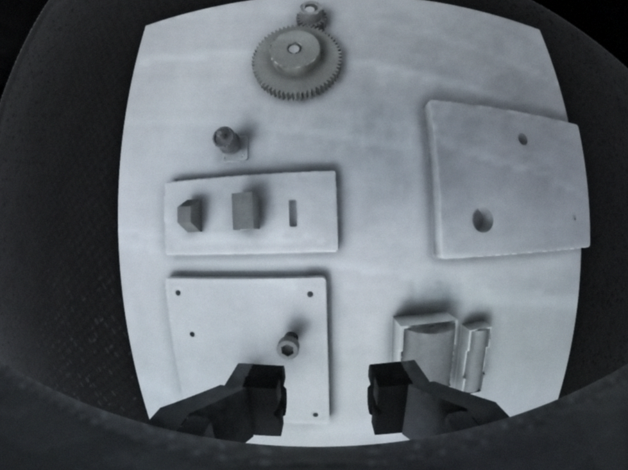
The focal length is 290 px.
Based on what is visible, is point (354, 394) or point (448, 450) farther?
point (354, 394)

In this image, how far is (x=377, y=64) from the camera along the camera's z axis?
0.589ft

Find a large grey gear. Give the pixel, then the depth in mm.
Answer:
(311, 81), 171 mm

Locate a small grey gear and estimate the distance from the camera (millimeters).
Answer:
(307, 16), 163 millimeters

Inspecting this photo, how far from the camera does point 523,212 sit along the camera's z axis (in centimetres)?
16.4

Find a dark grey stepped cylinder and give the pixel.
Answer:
(225,134)

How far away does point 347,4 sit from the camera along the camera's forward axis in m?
0.179

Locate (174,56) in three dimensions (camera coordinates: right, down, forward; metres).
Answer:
(-0.114, -0.145, 0.185)

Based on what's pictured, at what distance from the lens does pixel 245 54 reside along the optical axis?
18.3cm

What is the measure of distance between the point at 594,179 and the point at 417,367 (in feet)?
0.908

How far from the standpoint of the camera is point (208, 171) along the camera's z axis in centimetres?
18.5

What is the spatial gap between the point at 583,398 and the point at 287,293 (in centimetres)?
16.0

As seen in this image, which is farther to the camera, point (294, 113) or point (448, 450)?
point (294, 113)

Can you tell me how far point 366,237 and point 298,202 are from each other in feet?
0.160

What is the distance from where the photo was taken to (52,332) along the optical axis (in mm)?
199

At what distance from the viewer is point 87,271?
7.71 inches

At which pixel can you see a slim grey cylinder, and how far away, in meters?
(470, 385), 0.166 meters

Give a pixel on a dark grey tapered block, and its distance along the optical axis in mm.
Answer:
[192,210], 162 mm

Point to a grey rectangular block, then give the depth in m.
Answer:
(246, 207), 0.159 m

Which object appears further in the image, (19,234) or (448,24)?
(19,234)

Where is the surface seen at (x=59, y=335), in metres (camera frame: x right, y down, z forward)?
(-0.258, 0.101, 0.198)

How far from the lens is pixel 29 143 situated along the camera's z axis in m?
0.199

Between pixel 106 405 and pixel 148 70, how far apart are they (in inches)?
12.32
